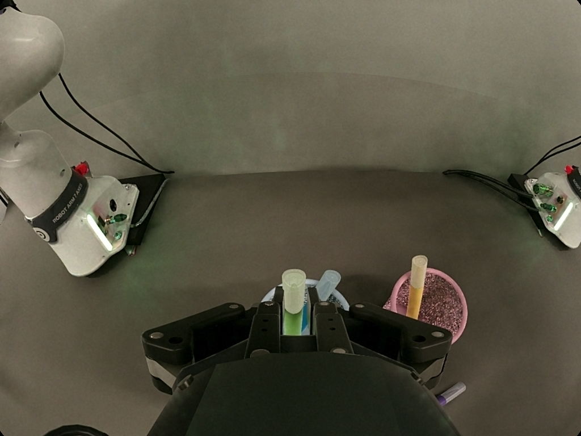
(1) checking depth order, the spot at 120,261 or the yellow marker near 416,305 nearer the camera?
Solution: Looks like the yellow marker near 416,305.
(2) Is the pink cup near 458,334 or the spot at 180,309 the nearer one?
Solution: The pink cup near 458,334, by the look of it.
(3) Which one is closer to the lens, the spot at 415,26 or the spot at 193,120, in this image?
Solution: I'd say the spot at 415,26.
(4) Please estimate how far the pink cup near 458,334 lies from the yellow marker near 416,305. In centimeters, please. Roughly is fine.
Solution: About 6 cm, straight-line.
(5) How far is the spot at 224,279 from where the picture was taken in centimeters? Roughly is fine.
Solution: Maybe 35 cm.
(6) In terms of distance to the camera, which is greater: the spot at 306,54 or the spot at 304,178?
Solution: The spot at 304,178 is the farther one.
